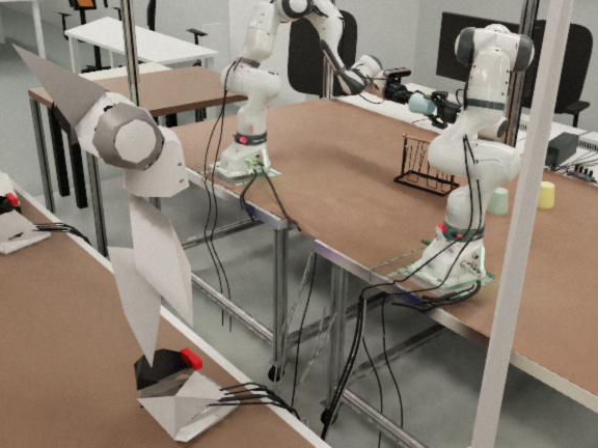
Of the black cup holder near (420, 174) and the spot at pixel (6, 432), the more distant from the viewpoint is the black cup holder near (420, 174).
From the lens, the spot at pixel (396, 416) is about 2.53 m away.
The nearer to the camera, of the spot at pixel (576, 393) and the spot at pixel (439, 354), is the spot at pixel (576, 393).
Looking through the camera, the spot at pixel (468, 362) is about 2.84 m away.
